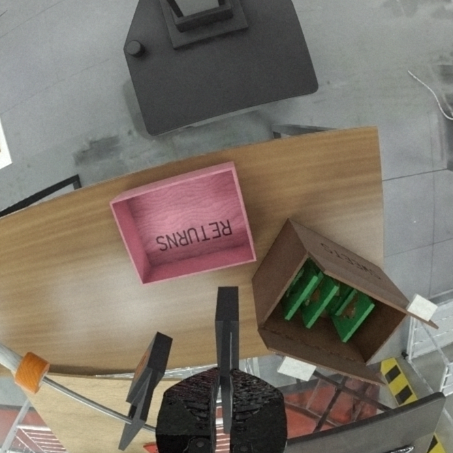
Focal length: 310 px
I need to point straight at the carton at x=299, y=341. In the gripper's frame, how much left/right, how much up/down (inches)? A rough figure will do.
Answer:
3 inches right, 2 inches down
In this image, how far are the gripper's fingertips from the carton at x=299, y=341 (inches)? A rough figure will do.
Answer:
about 8 inches
